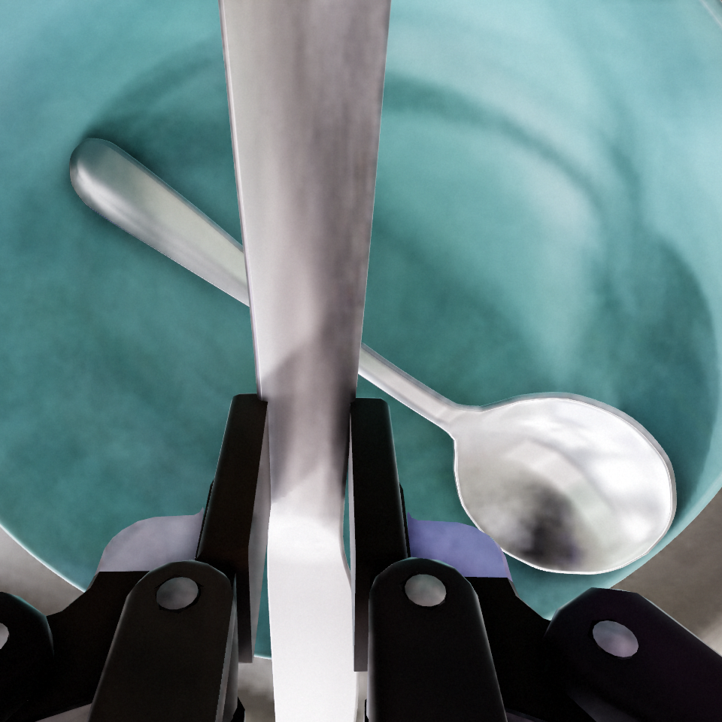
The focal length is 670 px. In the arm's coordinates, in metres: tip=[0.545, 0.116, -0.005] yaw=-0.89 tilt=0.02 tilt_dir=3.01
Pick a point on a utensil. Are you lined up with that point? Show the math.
Utensil: pixel (521, 460)
Going straight down, the gripper lands at: (313, 341)
Gap right in the image ≈ 0.048 m
Gap up in the image ≈ -0.028 m
Image right, in the arm's axes = (cos(yaw), sin(yaw)) = (cos(-0.89), sin(-0.89)) = (0.629, -0.777)
Image up, in the arm's axes = (-sin(yaw), cos(yaw)) = (0.777, 0.629)
Move = gap right · image right + gap up · image up = 0.048 · (0.629, -0.777) + (-0.028) · (0.777, 0.629) = (0.008, -0.055) m
Goal = tip + move = (0.545, 0.116) + (0.008, -0.055) = (0.553, 0.061) m
Length of the move = √(0.008² + (-0.055)²) = 0.056 m
Lined up (within 0.02 m)? 0.056 ≥ 0.02, so no
